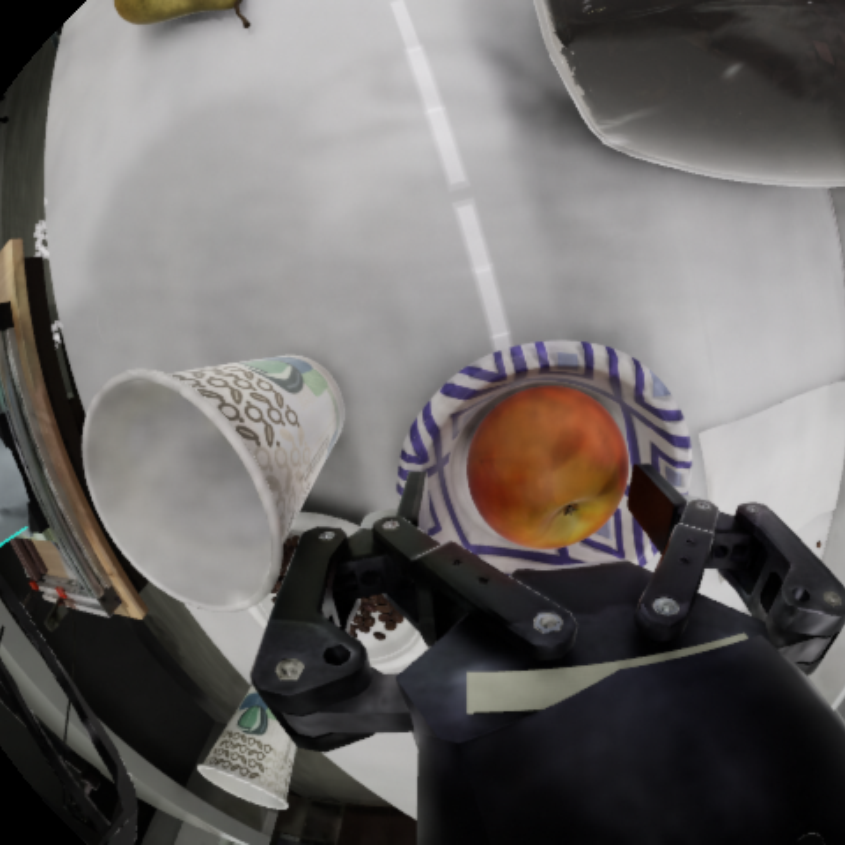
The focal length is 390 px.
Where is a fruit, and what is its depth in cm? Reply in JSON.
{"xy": [548, 460], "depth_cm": 14.4}
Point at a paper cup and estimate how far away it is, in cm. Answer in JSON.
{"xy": [191, 446], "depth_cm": 15.4}
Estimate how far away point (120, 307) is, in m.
0.184
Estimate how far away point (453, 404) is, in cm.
16.6
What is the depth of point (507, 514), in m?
0.153
